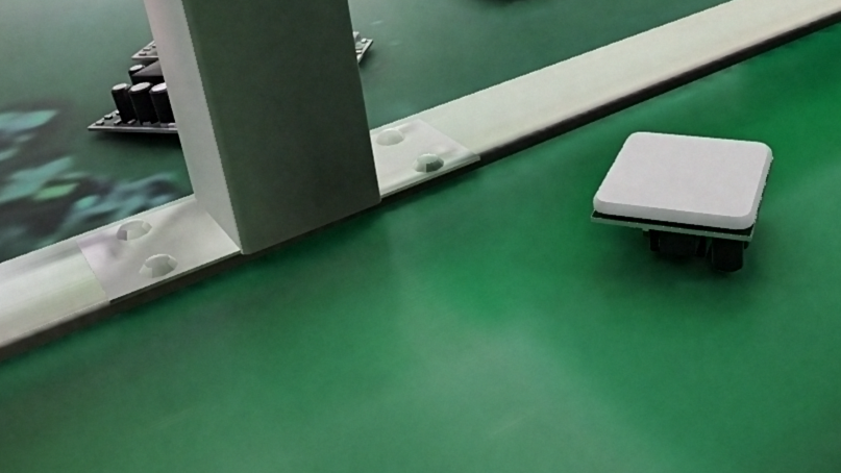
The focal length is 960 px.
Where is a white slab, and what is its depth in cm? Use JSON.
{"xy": [720, 175], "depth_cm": 22.3}
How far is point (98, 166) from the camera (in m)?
0.302
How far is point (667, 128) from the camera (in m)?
0.291
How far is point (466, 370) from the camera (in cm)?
20.0
